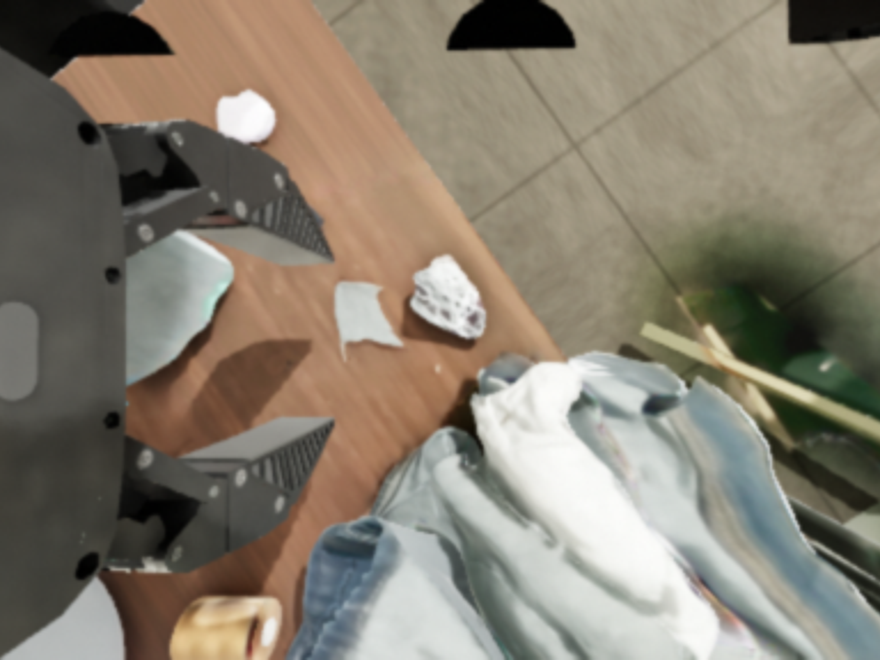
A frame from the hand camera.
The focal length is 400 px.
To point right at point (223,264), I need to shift 7 cm left and 5 cm up.
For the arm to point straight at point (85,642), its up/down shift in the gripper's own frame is 17 cm down.
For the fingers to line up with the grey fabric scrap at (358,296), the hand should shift 1 cm right.
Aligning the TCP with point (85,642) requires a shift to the left.
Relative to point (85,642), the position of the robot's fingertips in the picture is higher.
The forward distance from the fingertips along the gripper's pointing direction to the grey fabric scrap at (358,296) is 4 cm.
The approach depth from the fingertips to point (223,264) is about 3 cm.
